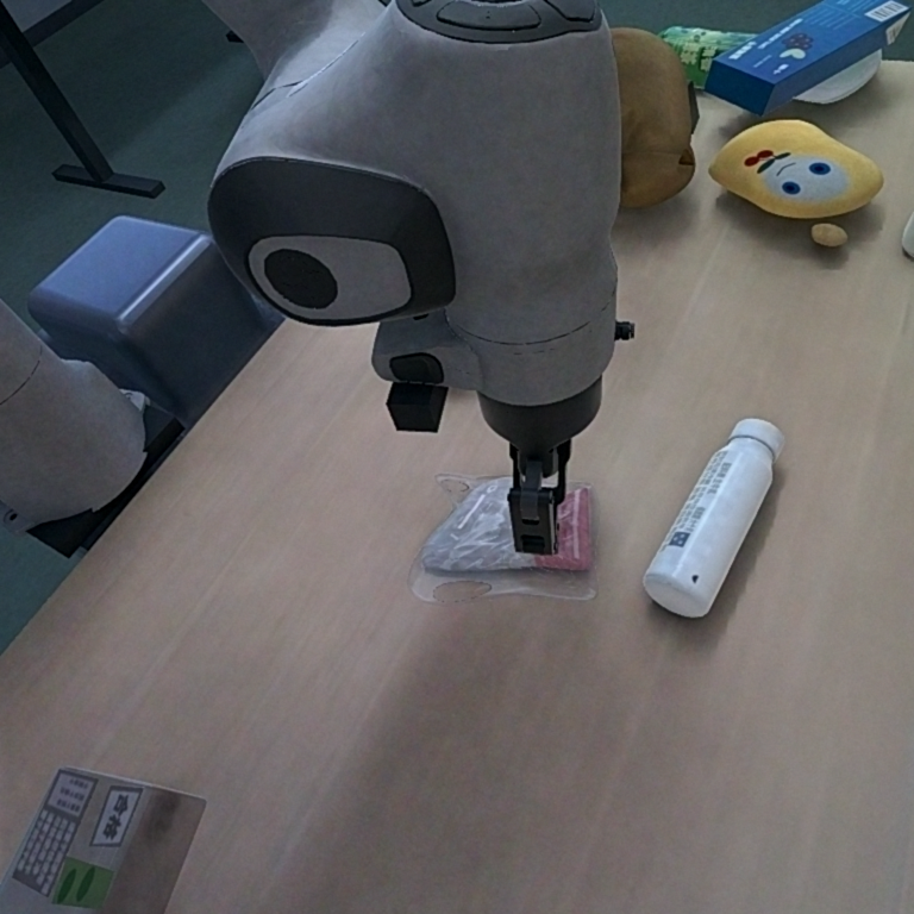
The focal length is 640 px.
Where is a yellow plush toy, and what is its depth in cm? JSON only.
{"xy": [765, 156], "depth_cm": 67.6}
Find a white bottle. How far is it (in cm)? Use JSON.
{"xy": [687, 582], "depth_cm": 45.0}
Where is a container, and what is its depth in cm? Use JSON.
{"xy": [138, 877], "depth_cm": 40.3}
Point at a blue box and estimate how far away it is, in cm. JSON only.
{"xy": [807, 42], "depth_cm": 74.5}
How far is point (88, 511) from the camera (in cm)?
62.3
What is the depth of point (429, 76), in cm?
21.3
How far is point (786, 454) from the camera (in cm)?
54.9
